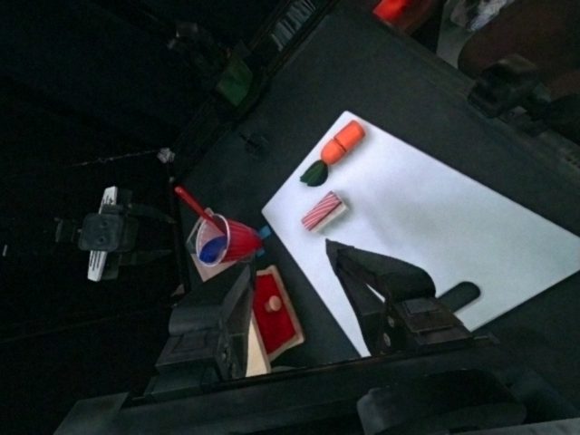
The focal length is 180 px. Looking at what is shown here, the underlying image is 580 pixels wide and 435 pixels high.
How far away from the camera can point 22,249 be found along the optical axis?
0.209m

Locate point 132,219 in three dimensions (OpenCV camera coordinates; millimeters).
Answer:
(-215, 3, 241)

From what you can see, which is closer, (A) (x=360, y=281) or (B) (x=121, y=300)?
(A) (x=360, y=281)

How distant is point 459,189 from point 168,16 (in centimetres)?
81.2

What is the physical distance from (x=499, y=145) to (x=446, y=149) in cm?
5.2

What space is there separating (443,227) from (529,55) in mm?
439

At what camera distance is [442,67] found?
0.907 feet

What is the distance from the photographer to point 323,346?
29.7 cm

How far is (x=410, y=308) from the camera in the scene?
0.225ft

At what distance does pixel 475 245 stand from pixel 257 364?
31.5 centimetres

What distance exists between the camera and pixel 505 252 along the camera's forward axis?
0.666 ft

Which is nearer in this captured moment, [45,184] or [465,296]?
[465,296]

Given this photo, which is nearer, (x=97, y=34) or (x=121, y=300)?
(x=121, y=300)

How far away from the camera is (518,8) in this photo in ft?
1.206

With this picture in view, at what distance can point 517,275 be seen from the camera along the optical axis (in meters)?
0.195

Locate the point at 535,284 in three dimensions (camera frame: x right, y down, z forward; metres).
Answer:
(0.262, 0.071, 0.188)

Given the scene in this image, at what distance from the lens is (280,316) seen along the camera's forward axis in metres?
0.309
